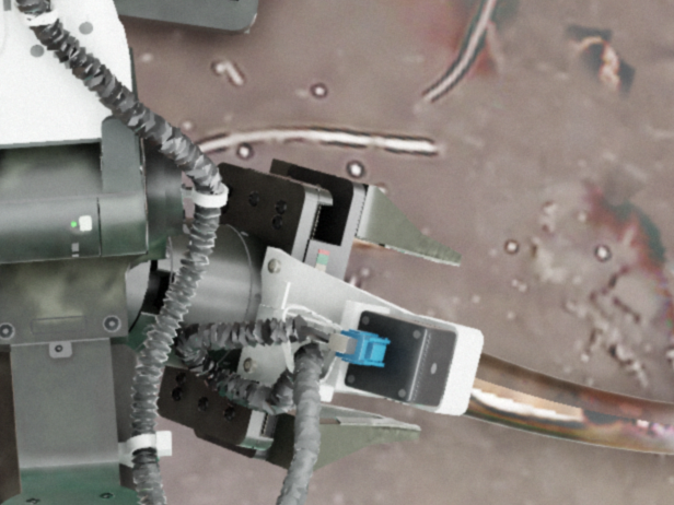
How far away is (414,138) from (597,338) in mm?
113

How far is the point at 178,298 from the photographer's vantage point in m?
1.461

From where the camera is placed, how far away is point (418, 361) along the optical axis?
4.854 ft

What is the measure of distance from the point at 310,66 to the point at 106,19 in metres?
0.327

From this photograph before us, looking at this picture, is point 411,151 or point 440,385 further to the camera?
point 411,151

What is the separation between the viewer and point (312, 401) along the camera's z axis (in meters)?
1.452

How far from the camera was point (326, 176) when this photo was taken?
61.65 inches

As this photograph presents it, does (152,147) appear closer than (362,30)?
Yes

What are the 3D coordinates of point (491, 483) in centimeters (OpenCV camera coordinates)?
(6.3, 9.5, 167.8)

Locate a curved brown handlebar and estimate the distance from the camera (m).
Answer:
(513, 385), 1.638 m

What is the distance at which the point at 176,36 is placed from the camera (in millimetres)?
1714

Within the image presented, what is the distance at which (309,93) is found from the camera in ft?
5.606

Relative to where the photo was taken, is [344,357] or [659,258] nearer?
[344,357]

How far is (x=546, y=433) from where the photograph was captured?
64.79 inches

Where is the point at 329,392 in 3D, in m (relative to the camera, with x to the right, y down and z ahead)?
(-0.003, 0.051, 1.488)

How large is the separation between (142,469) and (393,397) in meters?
0.098

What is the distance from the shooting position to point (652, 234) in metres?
1.703

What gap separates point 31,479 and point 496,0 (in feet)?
1.232
